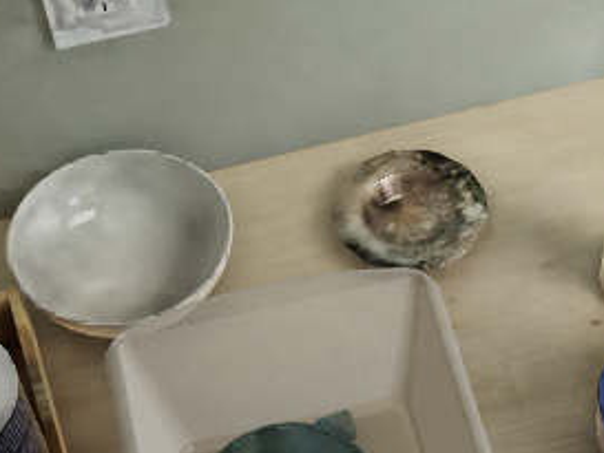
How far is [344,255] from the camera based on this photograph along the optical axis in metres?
1.026

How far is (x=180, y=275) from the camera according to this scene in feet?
3.325

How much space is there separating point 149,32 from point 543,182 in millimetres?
289

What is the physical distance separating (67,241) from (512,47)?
333 mm

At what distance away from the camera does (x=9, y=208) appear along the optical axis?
1062mm

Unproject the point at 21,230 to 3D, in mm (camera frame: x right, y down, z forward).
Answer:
(-179, 3, 1002)

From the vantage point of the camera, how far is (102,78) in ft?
3.243

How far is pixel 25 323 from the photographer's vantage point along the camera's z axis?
0.949 m

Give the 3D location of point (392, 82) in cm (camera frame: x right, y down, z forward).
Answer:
(6.3, -10.0, 106.3)

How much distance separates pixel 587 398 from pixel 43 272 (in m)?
0.359

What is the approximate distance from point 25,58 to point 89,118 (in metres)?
0.069

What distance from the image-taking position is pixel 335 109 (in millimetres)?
1068

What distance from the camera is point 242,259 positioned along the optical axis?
1030 millimetres

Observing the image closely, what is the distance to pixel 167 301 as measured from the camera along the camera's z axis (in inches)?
39.38
